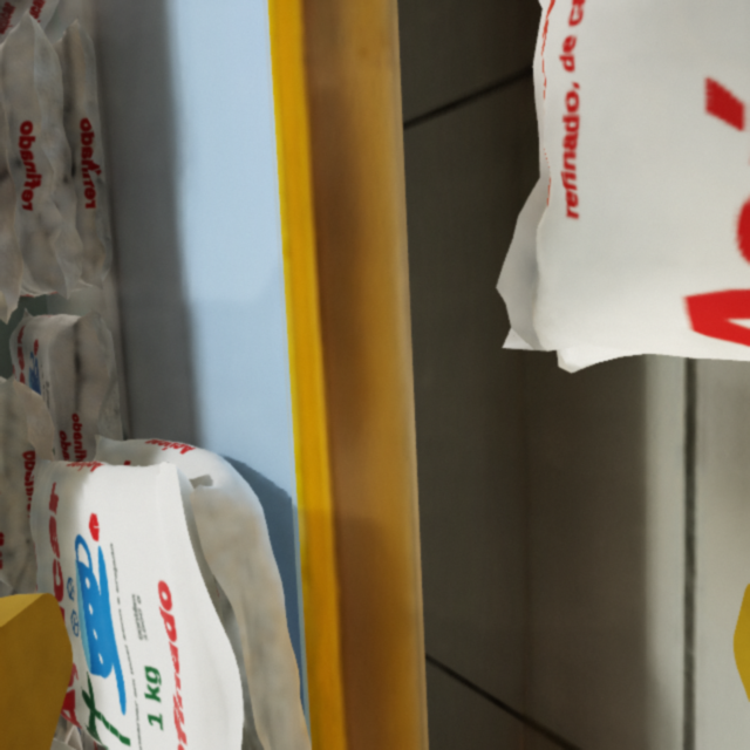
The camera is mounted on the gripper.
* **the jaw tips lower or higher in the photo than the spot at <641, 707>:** higher
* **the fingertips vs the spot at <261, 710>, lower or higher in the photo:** higher
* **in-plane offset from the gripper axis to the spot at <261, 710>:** 1.6in left, 4.7in down
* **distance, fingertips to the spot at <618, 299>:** 4.0in
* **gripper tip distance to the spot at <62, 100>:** 16.8in
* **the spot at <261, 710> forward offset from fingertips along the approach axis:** 2.9in
